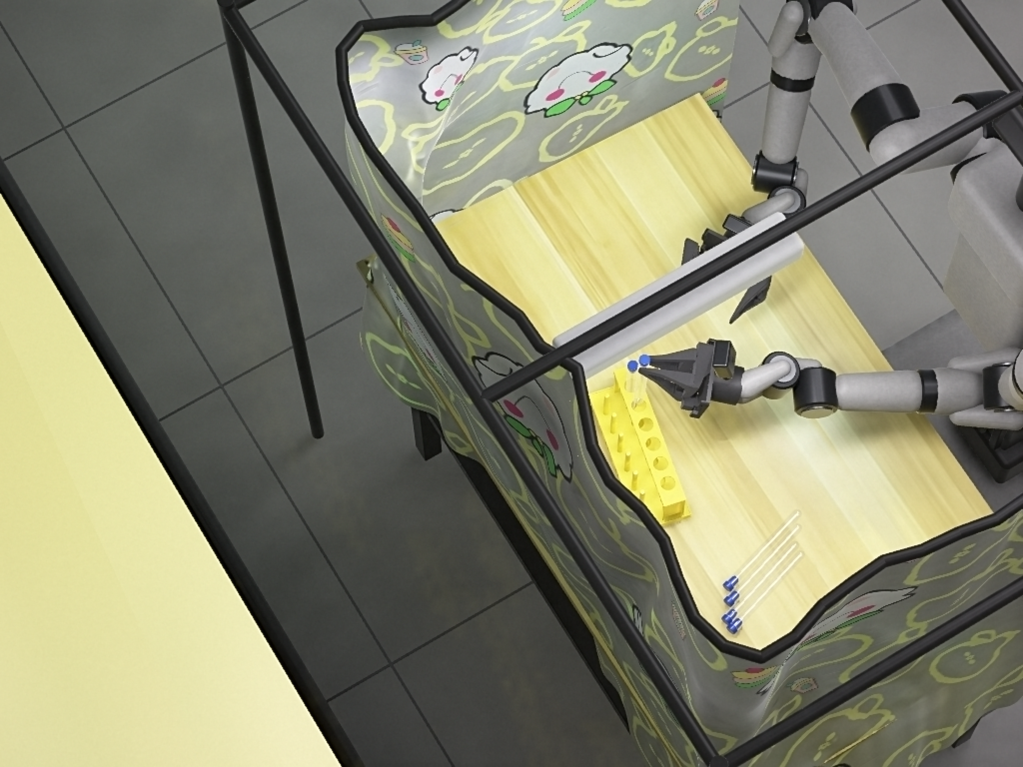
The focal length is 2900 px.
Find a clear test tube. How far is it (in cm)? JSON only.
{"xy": [744, 616], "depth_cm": 420.0}
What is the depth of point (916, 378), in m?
4.136
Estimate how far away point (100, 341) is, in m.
5.106
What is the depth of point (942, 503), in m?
4.276
